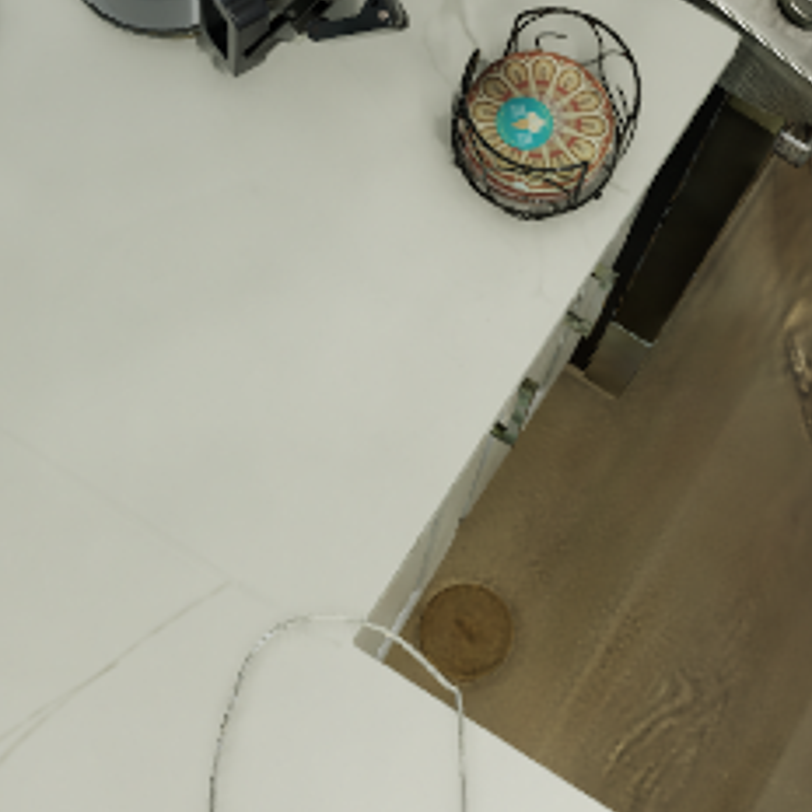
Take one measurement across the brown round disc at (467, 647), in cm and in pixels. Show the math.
Actual size ≈ 10.2 cm
Edges: (467, 585), (467, 682)
Size in pixels = 682 − 585 = 97 px
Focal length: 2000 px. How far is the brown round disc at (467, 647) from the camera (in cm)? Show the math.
Depth = focal length × actual size ÷ size in pixels = 2000 × 10.2 ÷ 97 = 210.3 cm
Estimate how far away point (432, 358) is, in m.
1.30
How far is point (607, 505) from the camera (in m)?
2.22
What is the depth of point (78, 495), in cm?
124.4
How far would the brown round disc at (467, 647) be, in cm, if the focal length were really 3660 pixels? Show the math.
Depth = focal length × actual size ÷ size in pixels = 3660 × 10.2 ÷ 97 = 384.9 cm
